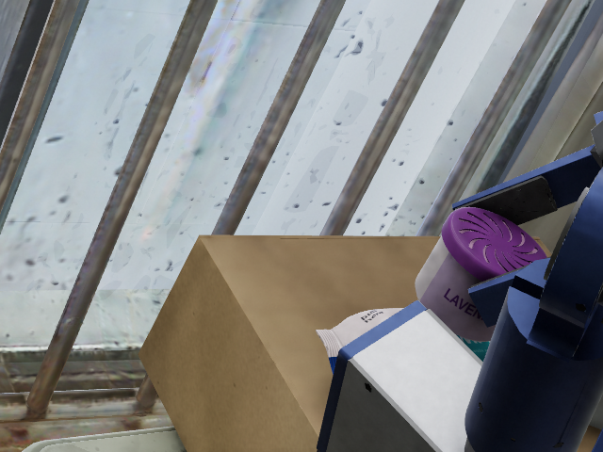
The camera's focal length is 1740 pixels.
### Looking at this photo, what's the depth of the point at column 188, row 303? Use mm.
1041 mm

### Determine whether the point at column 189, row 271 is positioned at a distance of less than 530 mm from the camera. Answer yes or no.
No

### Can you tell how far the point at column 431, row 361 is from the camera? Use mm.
694 mm

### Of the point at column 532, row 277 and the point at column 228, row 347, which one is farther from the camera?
The point at column 228, row 347

